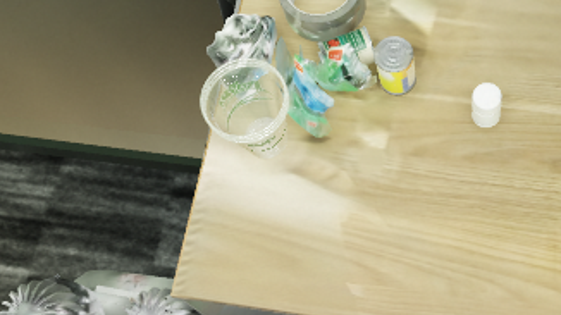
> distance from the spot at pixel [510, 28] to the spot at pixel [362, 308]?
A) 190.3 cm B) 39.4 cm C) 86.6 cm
B) 39.4 cm
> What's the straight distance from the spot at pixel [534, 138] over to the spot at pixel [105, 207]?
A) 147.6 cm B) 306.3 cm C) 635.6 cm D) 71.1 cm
A) 147.6 cm
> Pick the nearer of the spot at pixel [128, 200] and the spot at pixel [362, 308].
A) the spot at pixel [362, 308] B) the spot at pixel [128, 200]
A) the spot at pixel [362, 308]
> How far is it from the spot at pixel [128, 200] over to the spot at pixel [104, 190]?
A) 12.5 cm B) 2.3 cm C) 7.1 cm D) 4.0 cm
C) 7.1 cm
